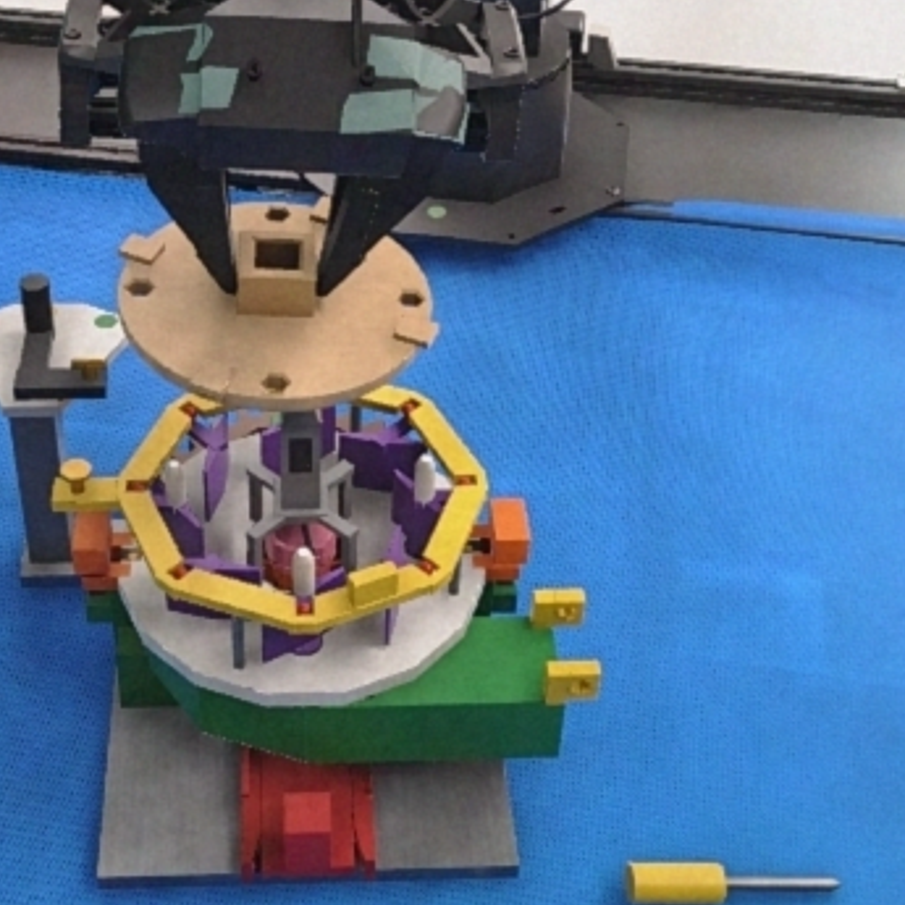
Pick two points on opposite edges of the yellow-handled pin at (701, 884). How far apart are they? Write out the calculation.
Physical span ≈ 8.5 cm
Edge pixels: (624, 884), (839, 884)
Span in the image = 839 − 624 = 215 px
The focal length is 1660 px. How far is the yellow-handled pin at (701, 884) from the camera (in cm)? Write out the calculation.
Distance = focal length × physical span / span in the image = 1660 × 8.5 / 215 = 65.6 cm
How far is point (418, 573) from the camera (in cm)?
62.9
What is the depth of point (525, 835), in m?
0.666
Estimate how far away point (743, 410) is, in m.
0.876
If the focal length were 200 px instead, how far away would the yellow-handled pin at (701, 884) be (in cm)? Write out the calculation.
Distance = focal length × physical span / span in the image = 200 × 8.5 / 215 = 7.9 cm
